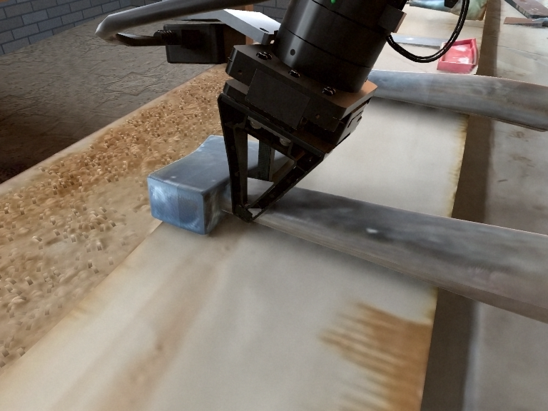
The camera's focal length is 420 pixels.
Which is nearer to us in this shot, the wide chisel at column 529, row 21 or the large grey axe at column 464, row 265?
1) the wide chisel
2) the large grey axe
2) the large grey axe
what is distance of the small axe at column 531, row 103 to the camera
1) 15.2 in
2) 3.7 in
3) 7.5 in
1) 15.2 in
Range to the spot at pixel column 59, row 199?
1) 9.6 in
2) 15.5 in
2) 15.5 in
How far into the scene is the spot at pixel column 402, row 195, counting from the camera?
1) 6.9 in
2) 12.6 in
2) 12.6 in
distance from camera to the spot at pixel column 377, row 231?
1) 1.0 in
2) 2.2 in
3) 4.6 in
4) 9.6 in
4) 9.6 in
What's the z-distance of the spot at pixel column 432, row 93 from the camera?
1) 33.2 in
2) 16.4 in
2) 16.4 in
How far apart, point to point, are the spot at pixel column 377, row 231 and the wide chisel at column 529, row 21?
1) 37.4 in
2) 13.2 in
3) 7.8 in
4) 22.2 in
1) 37.4 in
